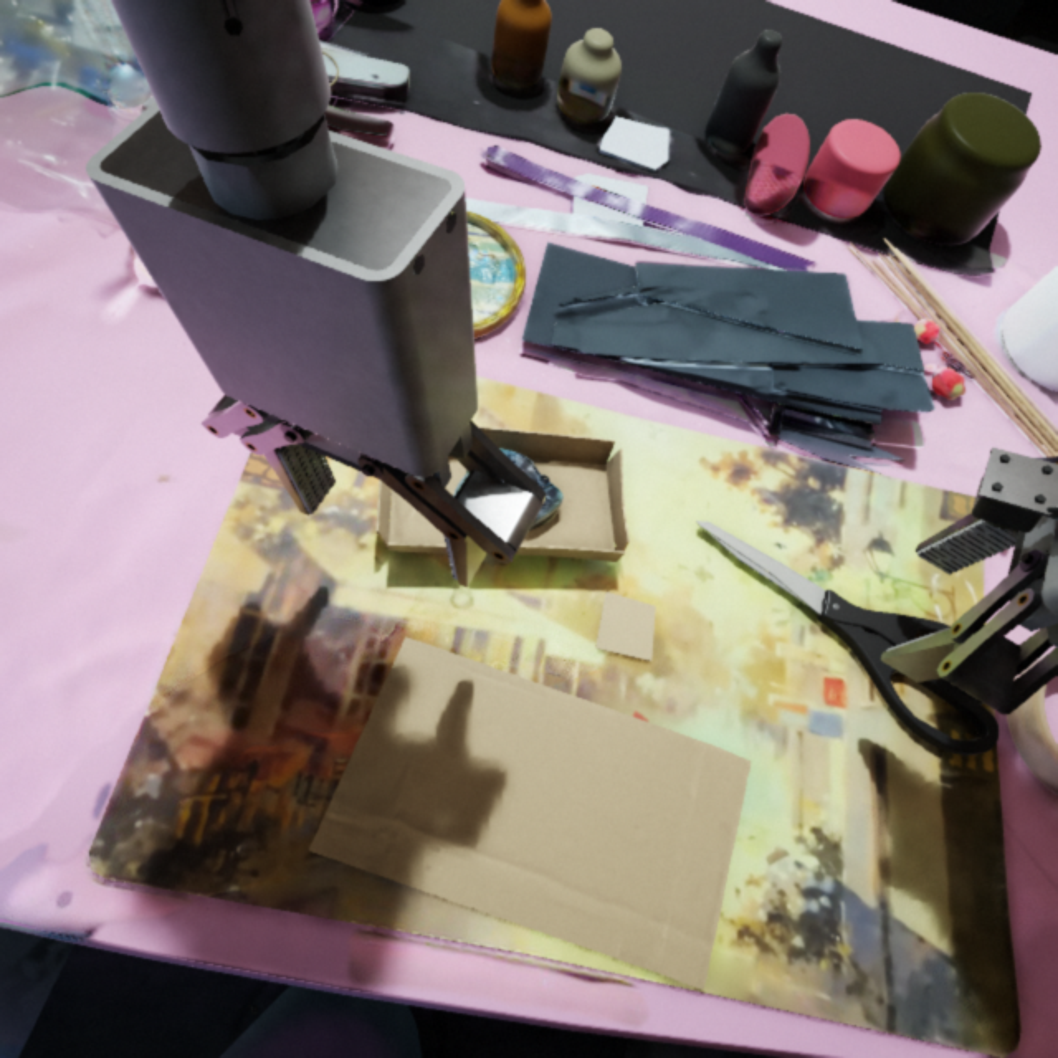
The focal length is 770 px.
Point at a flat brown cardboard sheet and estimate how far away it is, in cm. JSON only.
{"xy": [480, 748], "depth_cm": 41.2}
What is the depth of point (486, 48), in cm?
64.7
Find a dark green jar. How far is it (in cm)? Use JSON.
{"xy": [977, 133], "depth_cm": 57.3}
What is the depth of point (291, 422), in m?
0.28
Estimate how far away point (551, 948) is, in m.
0.38
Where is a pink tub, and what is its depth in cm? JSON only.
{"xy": [847, 190], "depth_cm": 60.2}
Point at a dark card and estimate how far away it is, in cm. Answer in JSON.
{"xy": [761, 293], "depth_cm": 55.7}
